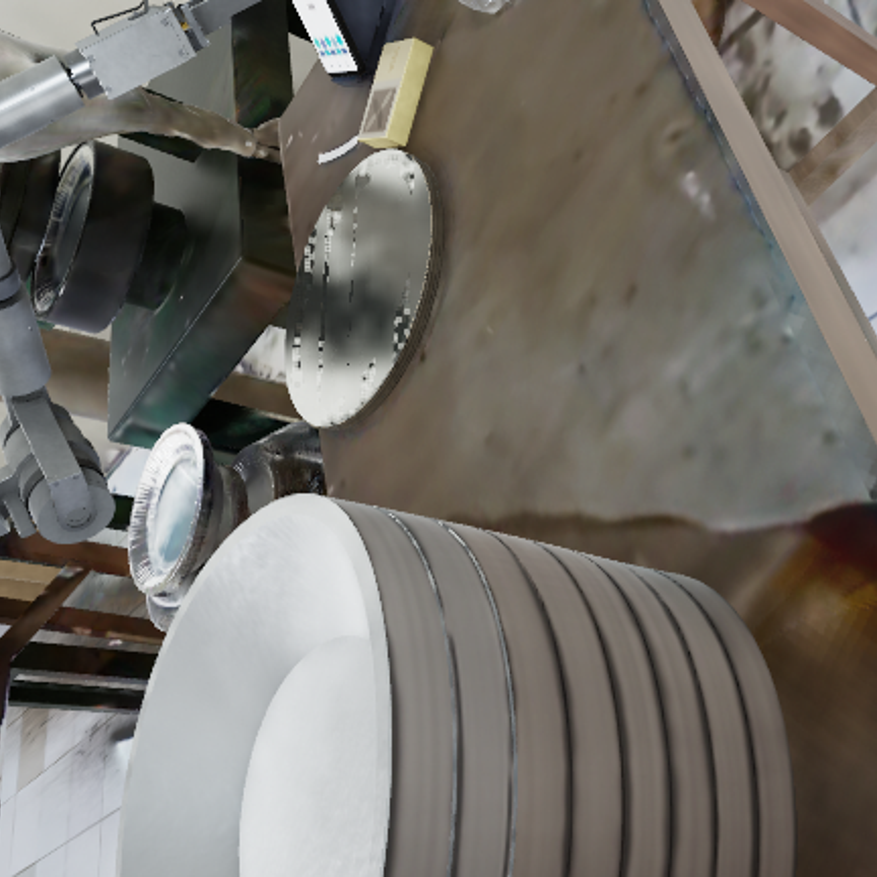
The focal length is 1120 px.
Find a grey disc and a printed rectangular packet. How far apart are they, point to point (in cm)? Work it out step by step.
Grey disc: pixel (368, 323), depth: about 94.2 cm
Printed rectangular packet: pixel (394, 96), depth: about 97.6 cm
Offset across the image: about 20.2 cm
Depth offset = 97.6 - 94.2 = 3.4 cm
Total distance = sqrt(offset across the image^2 + depth offset^2) = sqrt(20.2^2 + 3.4^2) = 20.5 cm
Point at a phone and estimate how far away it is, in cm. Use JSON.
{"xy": [346, 53], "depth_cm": 105.4}
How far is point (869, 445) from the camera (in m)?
0.534
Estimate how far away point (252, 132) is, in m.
1.336
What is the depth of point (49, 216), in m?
1.358
